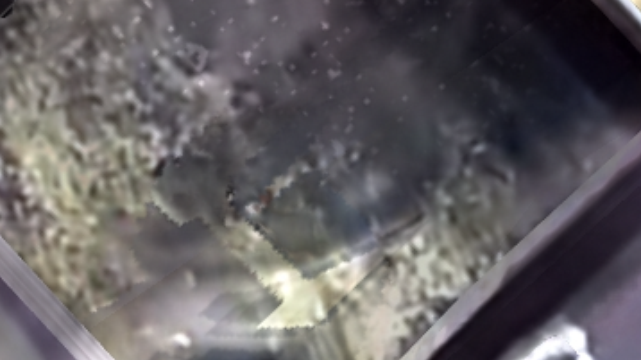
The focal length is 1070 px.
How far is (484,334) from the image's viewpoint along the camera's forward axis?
0.305 meters

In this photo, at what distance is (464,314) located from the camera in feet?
1.044

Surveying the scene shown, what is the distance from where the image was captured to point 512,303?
0.997 feet

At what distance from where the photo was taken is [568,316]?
301mm

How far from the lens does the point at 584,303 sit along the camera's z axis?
300 mm
